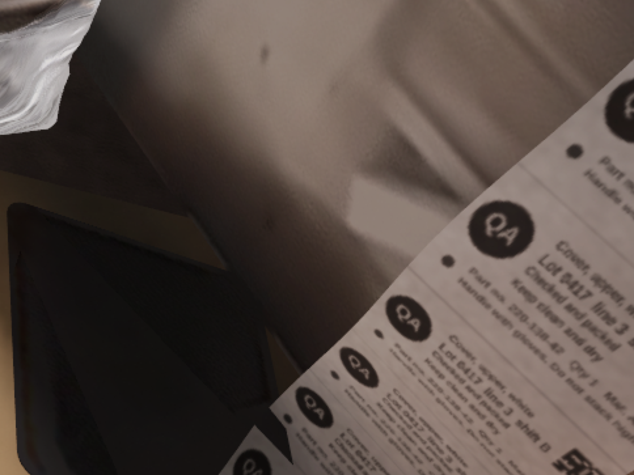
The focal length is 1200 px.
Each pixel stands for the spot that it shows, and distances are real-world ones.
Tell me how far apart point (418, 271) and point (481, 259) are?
0.024m

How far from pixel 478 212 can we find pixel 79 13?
235 mm

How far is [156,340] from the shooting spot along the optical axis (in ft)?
1.700

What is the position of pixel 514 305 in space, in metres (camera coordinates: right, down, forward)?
(0.059, 0.020, 0.373)

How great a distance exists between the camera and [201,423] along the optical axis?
0.501 m

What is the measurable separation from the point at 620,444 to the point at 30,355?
234 mm

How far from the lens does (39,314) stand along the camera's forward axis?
19.61 inches

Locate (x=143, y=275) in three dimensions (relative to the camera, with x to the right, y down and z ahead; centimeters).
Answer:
(-7.8, 1.7, 53.8)

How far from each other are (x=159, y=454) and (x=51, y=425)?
4.5cm

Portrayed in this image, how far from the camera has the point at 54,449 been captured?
45.9 centimetres

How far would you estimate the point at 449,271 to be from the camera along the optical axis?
0.381 m

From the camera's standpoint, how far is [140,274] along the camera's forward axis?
538 millimetres

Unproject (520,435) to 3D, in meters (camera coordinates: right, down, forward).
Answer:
(0.064, 0.063, 0.395)

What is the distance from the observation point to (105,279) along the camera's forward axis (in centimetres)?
52.8

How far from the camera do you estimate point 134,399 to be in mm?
492

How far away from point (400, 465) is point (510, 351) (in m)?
0.108

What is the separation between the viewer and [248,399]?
20.46 inches
